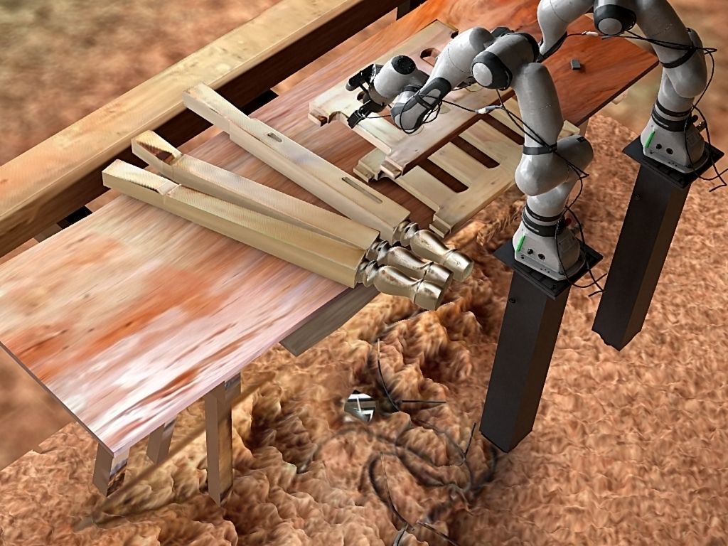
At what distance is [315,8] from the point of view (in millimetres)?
4875

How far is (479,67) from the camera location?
12.565 feet

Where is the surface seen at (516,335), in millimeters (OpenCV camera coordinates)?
(481, 196, 4462)

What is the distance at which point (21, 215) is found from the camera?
425.1 centimetres

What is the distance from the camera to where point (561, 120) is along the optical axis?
388.6 centimetres

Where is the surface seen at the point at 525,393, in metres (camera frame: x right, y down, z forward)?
(0.531, 0.396, 4.644)

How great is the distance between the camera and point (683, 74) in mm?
4189

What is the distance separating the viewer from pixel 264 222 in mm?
4167

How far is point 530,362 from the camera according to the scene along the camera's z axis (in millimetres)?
4492

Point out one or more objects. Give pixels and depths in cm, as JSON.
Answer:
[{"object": "turned wooden furniture leg", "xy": [424, 292], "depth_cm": 402.6}]

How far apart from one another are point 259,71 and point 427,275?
108.7cm

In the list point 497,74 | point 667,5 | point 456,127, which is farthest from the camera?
point 456,127

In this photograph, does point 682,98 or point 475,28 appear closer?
point 475,28

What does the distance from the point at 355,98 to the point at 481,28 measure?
0.661 metres

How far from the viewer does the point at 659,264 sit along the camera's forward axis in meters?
4.940

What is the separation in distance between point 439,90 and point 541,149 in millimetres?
360

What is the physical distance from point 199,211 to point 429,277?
28.17 inches

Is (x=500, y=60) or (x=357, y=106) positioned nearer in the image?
(x=500, y=60)
